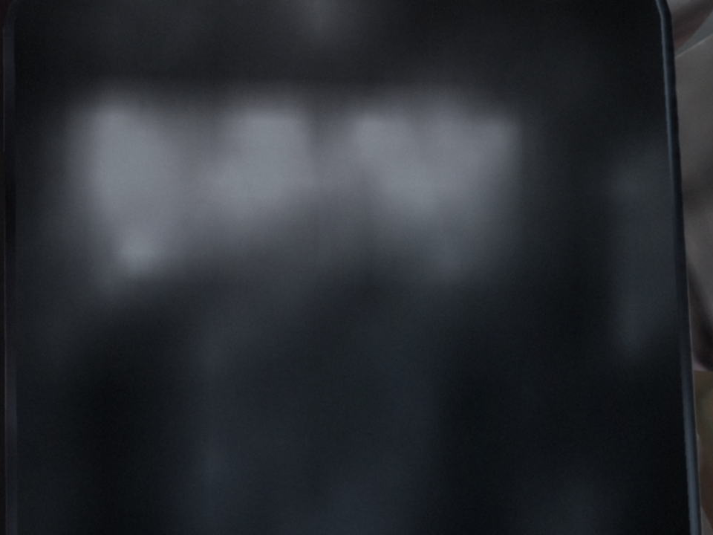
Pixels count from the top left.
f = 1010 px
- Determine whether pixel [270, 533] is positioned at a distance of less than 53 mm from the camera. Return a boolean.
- false
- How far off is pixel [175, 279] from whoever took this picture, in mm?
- 84 mm
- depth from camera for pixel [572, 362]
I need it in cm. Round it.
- 8 cm
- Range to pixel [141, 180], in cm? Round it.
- 8 cm
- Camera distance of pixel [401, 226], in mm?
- 84 mm
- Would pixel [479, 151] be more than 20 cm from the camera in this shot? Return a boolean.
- false
